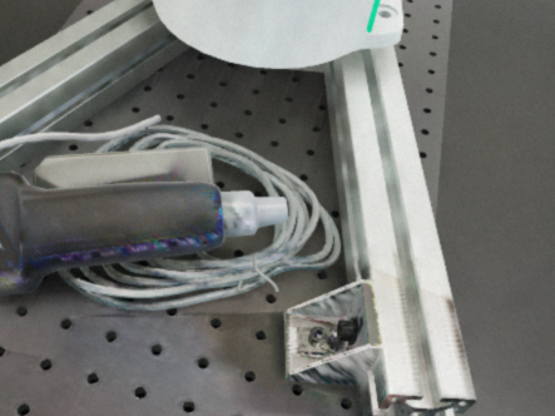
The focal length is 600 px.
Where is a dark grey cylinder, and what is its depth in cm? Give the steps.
Pixel: (72, 197)
Edges: (112, 151), (137, 260)
Size in pixels = √((137 − 112)² + (260 − 151)²) = 112 px
Real size ≈ 5.9 cm
Depth = focal length × real size / size in pixels = 600 × 5.9 / 112 = 31.6 cm
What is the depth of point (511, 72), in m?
0.500
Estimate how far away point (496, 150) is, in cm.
44.0
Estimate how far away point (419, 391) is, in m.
0.262
